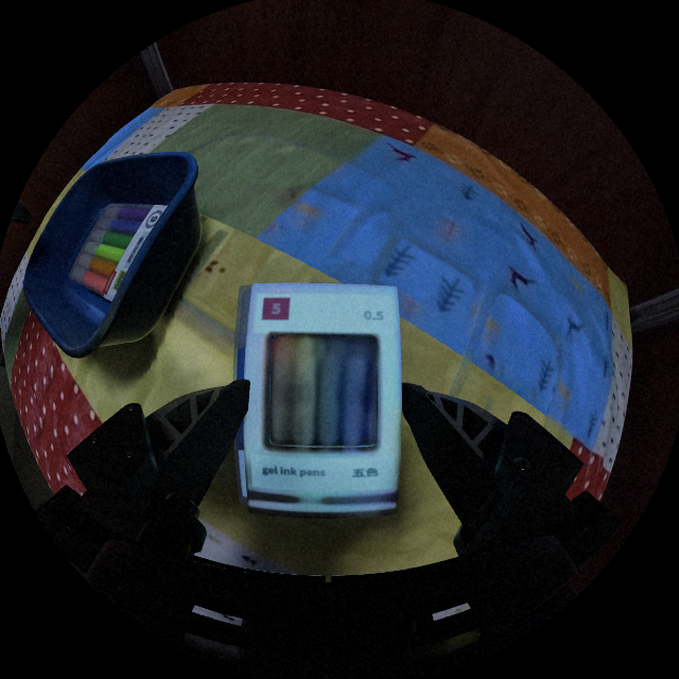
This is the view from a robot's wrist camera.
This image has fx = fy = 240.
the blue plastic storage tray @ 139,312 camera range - 118 millimeters
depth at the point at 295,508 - 98 millimeters
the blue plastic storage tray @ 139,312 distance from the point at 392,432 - 168 millimeters
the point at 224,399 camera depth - 84 millimeters
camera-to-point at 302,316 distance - 117 millimeters
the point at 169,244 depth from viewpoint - 122 millimeters
